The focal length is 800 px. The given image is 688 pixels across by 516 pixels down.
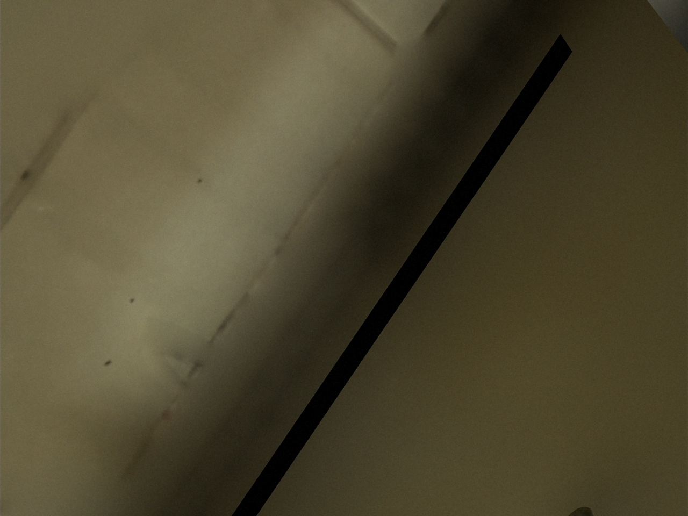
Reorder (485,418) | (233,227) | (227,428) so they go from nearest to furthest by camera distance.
(233,227) < (227,428) < (485,418)

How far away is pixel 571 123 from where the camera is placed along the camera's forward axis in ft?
1.860

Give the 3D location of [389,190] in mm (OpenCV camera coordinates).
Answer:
(29, -43, 516)

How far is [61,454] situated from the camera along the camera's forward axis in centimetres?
46.8

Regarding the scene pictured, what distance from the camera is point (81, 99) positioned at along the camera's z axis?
1.369ft

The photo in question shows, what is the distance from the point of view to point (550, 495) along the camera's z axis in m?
0.671

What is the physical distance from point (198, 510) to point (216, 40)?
0.969ft

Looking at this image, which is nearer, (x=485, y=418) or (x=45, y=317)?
(x=45, y=317)

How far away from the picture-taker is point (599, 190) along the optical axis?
59.7cm

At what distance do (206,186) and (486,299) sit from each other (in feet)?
0.745

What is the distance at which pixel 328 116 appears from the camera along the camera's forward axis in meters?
0.482

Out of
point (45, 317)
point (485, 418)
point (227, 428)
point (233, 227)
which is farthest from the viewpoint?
point (485, 418)

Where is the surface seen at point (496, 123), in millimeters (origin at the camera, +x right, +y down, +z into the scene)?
(102, -90, 538)

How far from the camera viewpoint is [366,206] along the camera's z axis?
1.679ft

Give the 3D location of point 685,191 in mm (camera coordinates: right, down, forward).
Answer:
(271, -53, 638)

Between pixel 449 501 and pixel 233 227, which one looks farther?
pixel 449 501

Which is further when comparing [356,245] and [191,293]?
[356,245]

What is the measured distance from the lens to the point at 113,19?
0.413 m

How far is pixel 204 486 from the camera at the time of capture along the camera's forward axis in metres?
0.518

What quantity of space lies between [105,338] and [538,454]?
0.368 meters

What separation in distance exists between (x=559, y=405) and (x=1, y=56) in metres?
0.475

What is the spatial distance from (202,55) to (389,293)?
19.9 cm

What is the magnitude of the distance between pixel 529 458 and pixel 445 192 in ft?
0.809
